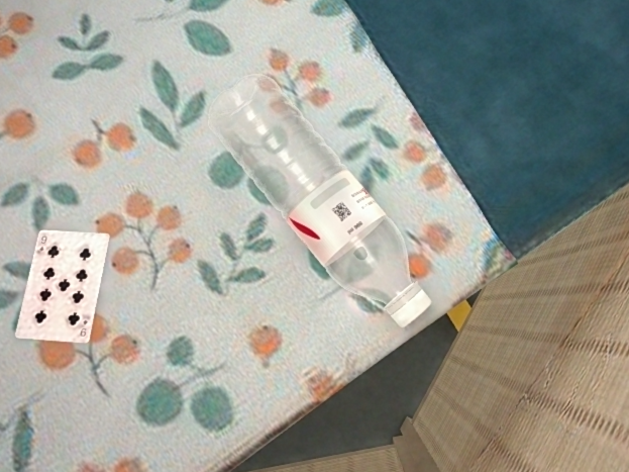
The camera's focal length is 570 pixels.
Input: Estimate the clear plastic water bottle at 342,208's real width, not how big it looks in the image. (Unit: centimetres) Round it.
Output: 6
Input: Measure the clear plastic water bottle at 342,208 for me, longest side. (Unit: centimetres) Round it.
Output: 21
Input: If I'm looking through this camera, how far away is the clear plastic water bottle at 342,208 in centimetres? Round it.
Output: 41
